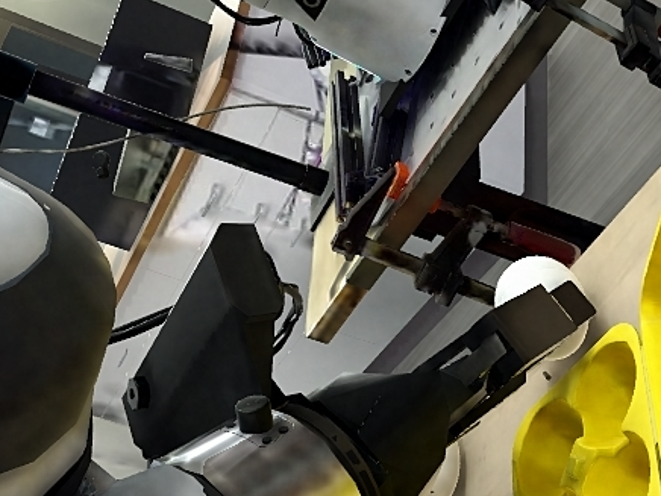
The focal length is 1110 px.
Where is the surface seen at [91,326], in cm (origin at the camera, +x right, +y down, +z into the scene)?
(-7.3, 2.4, 35.0)

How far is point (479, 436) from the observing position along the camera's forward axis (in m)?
0.642

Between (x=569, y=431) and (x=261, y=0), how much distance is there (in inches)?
22.05

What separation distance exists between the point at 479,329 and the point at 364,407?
5.6cm

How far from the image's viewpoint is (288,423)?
422 millimetres

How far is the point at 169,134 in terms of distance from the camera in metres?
1.217

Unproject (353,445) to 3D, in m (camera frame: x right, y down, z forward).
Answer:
(0.009, 0.077, 0.437)

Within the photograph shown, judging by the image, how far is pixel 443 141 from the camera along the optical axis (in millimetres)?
954

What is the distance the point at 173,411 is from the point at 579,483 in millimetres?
175

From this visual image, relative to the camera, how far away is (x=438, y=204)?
1.009m

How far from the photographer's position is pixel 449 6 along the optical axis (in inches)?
36.94

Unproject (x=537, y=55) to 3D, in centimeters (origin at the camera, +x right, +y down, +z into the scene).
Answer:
(16.4, -15.3, 87.3)

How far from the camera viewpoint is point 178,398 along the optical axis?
47.4 cm

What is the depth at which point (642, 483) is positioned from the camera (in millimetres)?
455

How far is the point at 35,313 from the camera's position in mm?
332
